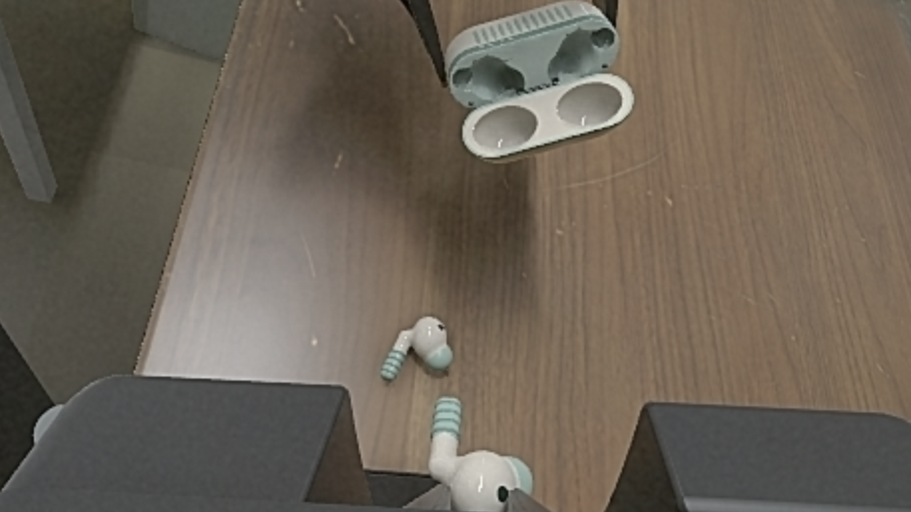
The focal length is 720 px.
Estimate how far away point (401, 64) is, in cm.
37.9
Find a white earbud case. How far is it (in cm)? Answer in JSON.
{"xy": [513, 60], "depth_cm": 25.0}
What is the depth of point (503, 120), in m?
0.264
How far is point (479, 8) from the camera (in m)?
0.414
